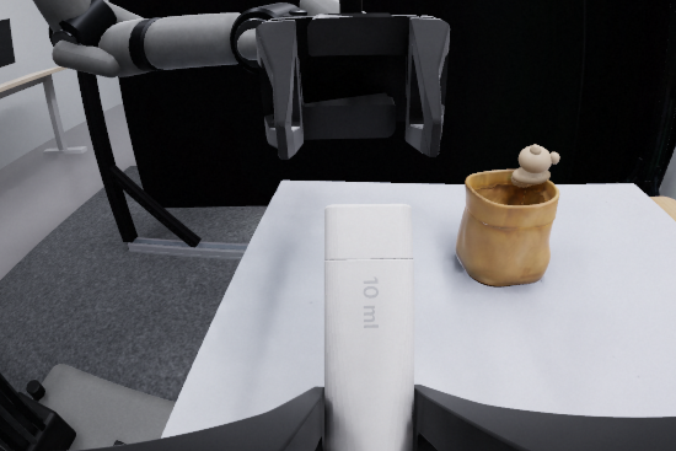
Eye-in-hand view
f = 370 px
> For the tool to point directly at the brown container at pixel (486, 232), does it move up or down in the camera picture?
up
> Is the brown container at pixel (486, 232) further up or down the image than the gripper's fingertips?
up
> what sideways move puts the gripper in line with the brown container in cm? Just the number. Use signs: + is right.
+10.0
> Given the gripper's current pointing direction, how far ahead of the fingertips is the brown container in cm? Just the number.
17.6
